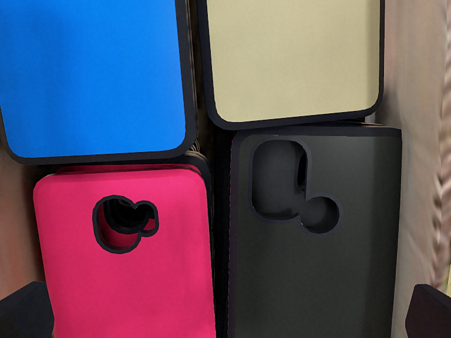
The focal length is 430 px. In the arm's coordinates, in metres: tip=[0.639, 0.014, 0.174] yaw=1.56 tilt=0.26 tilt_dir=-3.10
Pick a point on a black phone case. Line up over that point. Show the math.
Black phone case: pixel (295, 301)
Going straight down, the gripper lands at: (231, 202)
Gap right in the picture ≈ 0.029 m
Gap up in the picture ≈ -0.046 m
Picture right, in the arm's axes = (cos(yaw), sin(yaw)) = (cos(1.56), sin(1.56)) = (0.011, 1.000)
Picture up, in the arm's axes = (-sin(yaw), cos(yaw)) = (-1.000, 0.011)
Move = gap right · picture right + gap up · picture up = 0.029 · (0.011, 1.000) + (-0.046) · (-1.000, 0.011) = (0.046, 0.028) m
New position = tip + move = (0.639, 0.014) + (0.046, 0.028) = (0.685, 0.042) m
Length of the move = √(0.046² + 0.028²) = 0.054 m
Lined up before the move (within 0.02 m)? 0.054 ≥ 0.02, so no
